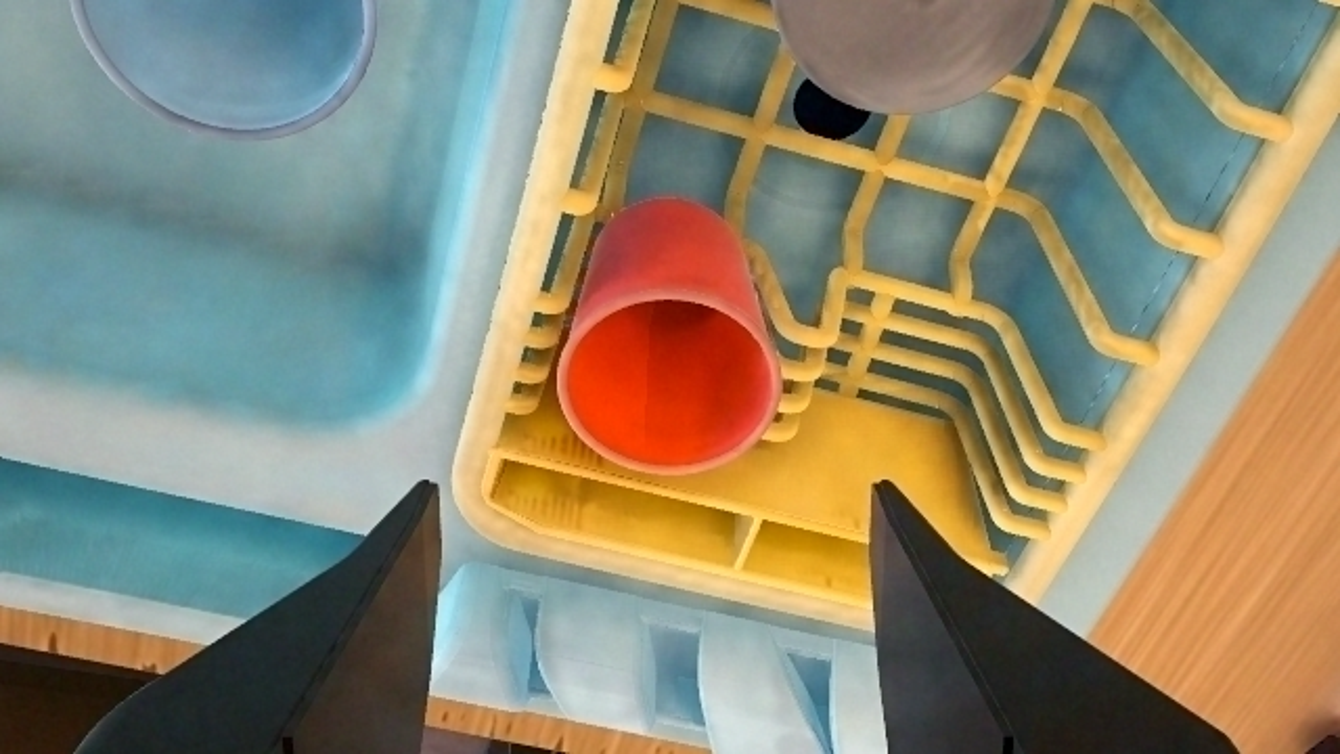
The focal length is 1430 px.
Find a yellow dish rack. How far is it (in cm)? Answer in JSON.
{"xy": [817, 562], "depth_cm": 31.8}
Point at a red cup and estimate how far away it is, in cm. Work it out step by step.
Pixel: (643, 334)
Edges: (614, 215), (699, 470)
Size in pixels = sqrt((699 - 614)^2 + (470 - 215)^2) = 269 px
True size: about 5.6 cm
Distance = focal length * true size / size in pixels = 1430 * 5.6 / 269 = 29.8 cm
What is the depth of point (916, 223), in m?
0.328
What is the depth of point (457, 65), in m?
0.303
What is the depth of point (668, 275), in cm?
26.6
